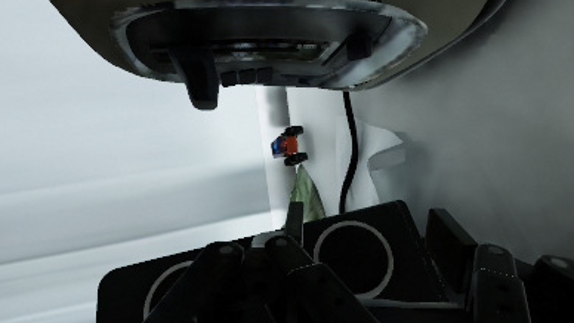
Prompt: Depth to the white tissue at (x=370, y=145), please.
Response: 28.2 cm

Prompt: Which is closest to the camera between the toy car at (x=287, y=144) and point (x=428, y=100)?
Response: point (x=428, y=100)

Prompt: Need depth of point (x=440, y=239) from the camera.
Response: 14.2 cm

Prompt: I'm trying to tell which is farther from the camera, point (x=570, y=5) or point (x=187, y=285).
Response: point (x=570, y=5)

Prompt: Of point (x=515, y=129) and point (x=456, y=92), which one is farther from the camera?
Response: point (x=456, y=92)

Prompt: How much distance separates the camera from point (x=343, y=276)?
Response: 16.9 cm

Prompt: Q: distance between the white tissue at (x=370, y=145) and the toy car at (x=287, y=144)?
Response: 20.5 cm

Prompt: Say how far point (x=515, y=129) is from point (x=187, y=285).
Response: 15.1 cm

